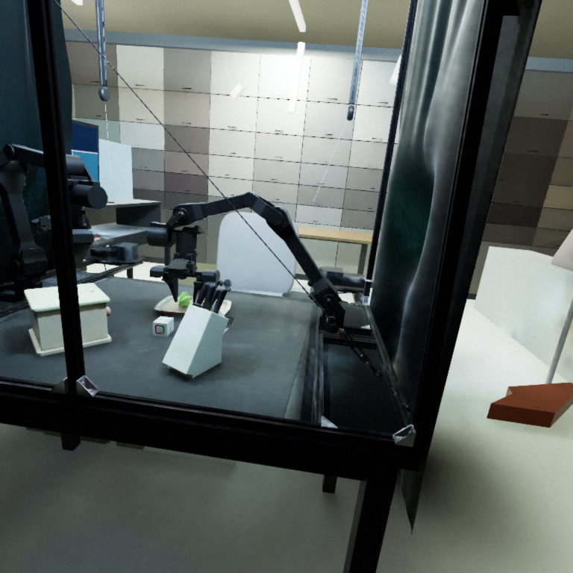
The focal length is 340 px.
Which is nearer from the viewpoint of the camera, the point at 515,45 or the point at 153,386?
the point at 515,45

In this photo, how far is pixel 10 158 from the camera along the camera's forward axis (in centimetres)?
89.5

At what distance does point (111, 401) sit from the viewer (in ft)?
1.95

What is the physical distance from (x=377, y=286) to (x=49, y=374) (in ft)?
3.01

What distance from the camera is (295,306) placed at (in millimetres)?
1213

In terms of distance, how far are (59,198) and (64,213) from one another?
0.02 m

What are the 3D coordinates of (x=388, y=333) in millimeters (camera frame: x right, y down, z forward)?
(315, 147, 1046)

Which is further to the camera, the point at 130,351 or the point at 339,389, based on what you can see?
the point at 130,351

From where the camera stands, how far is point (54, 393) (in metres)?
0.60

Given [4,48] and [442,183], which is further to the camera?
[4,48]

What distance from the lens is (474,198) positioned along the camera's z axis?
0.48m

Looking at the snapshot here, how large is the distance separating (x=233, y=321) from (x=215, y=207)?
343 mm

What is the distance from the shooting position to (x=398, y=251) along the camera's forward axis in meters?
1.00

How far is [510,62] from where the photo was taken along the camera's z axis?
1.387 ft

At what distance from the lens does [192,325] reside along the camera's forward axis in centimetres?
72.6

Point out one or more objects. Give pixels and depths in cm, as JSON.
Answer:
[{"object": "white block", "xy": [198, 323], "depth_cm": 72.1}]

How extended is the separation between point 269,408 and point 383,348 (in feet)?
1.28

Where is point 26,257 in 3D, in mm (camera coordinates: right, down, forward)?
(-745, -82, 969)
